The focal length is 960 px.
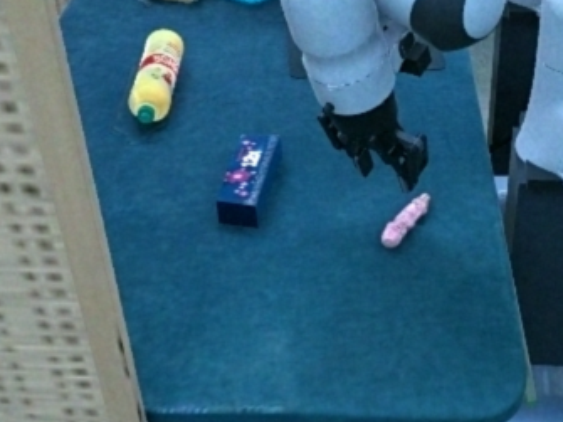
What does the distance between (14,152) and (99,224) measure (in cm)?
9.0

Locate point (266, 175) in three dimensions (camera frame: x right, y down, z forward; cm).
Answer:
(-1.9, -4.5, 122.5)

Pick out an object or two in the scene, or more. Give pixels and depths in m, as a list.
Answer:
- yellow bottle (160, 81): 1.404 m
- dark blue box (252, 165): 1.245 m

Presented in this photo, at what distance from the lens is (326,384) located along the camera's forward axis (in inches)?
38.49

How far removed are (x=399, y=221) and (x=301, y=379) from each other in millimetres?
264

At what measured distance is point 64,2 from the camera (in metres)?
2.286

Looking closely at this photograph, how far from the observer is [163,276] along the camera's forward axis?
1.133 meters

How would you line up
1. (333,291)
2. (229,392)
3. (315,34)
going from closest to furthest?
(315,34)
(229,392)
(333,291)

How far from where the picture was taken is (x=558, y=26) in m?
1.136

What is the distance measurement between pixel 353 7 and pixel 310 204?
0.377m

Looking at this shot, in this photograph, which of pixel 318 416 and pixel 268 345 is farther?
pixel 268 345

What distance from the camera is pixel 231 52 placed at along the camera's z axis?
1580mm

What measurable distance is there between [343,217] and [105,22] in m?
0.712

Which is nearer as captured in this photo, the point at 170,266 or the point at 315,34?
the point at 315,34

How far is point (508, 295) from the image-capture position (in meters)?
1.066

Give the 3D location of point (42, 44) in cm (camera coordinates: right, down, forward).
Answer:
(-17.1, -11.9, 70.3)

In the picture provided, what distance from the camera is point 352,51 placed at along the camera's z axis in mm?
933

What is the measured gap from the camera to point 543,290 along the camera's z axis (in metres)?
1.342
